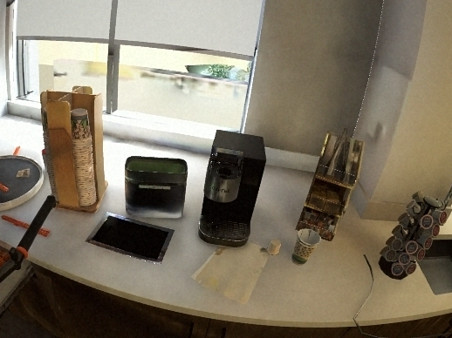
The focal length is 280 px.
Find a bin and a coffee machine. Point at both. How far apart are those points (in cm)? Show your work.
Bin: at (149, 191), depth ≈ 100.7 cm
Coffee machine: at (243, 172), depth ≈ 97.9 cm
Offset in the image plane ≈ 35.5 cm
Depth offset = 100.7 - 97.9 = 2.8 cm
Distance = sqrt(offset in the image plane^2 + depth offset^2) = sqrt(35.5^2 + 2.8^2) = 35.6 cm
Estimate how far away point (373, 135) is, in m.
1.258
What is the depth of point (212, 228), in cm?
99.1
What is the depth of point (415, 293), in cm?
72.7
